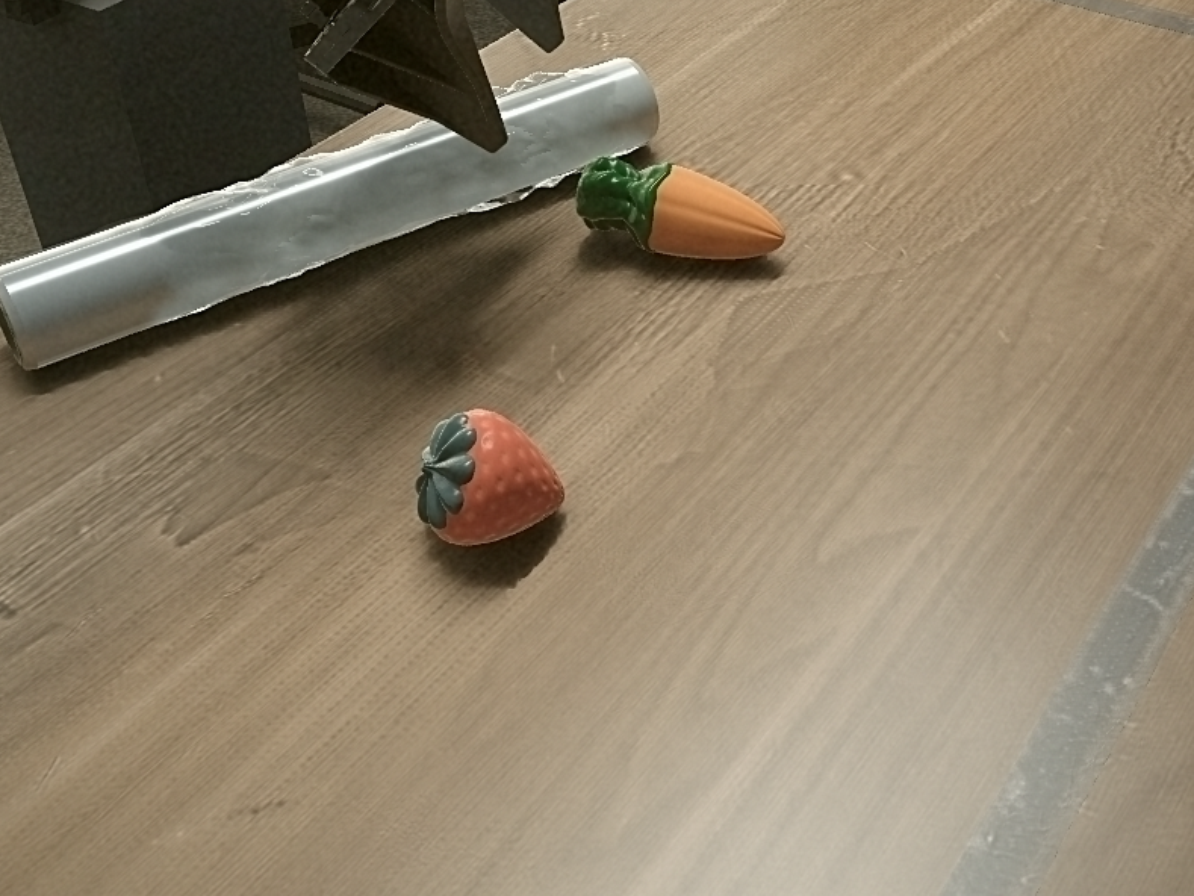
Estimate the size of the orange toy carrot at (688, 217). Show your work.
Physical size ≈ 9.0 cm
Opposite edges: (581, 176), (774, 251)
Size in the image = √((774 − 581)² + (251 − 176)²) = 207 px
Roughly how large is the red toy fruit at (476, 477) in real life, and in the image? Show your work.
Physical size ≈ 4.6 cm
Opposite edges: (417, 508), (538, 447)
Size in the image = √((538 − 417)² + (508 − 447)²) = 136 px
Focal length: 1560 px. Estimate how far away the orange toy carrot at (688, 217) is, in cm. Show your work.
Distance = focal length × physical size ÷ size in the image = 1560 × 9.0 ÷ 207 = 67.8 cm
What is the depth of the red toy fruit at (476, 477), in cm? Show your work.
Distance = focal length × physical size ÷ size in the image = 1560 × 4.6 ÷ 136 = 52.8 cm
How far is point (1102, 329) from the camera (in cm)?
64.0
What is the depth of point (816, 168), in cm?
75.0
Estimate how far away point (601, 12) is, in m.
0.899
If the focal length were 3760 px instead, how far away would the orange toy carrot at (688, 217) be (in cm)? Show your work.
Distance = focal length × physical size ÷ size in the image = 3760 × 9.0 ÷ 207 = 163.5 cm
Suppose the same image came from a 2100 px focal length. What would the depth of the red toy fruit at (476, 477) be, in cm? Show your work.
Distance = focal length × physical size ÷ size in the image = 2100 × 4.6 ÷ 136 = 71.0 cm
